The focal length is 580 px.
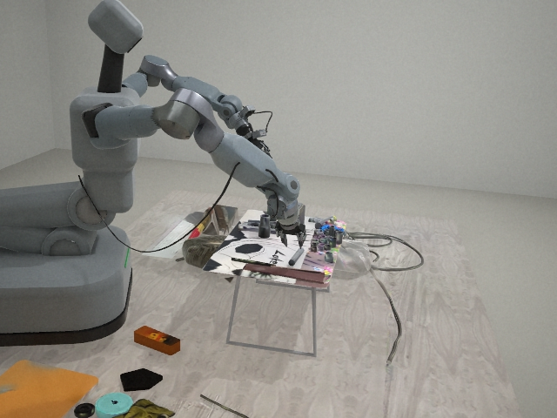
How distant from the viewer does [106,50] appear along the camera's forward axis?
5.910ft

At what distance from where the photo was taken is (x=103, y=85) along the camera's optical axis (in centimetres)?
182.6

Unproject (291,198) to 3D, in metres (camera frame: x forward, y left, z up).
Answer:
(1.614, -0.035, 0.030)

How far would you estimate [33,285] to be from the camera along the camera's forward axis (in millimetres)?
1753

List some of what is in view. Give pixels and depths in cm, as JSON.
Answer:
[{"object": "long maroon slab", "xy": [318, 279], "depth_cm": 177.4}, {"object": "orange block", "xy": [165, 347], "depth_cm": 188.8}, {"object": "teal disc", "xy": [114, 401], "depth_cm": 162.3}, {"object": "black slab", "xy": [148, 381], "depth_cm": 173.5}]

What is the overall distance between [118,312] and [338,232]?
2.648 ft

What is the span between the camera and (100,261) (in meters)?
1.90

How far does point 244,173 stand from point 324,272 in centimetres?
46.0

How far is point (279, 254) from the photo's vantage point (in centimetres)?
195.5

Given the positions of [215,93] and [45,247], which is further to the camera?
[215,93]

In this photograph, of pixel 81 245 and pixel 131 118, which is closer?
pixel 131 118

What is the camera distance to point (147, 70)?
7.629 feet

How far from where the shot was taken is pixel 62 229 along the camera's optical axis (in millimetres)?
1903

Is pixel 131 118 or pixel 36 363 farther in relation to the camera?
pixel 36 363

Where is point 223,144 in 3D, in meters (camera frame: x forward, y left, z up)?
(1.491, 0.142, 0.165)

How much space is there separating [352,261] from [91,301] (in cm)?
112.9

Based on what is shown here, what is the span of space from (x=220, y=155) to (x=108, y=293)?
2.139 ft

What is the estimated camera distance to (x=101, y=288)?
1814 millimetres
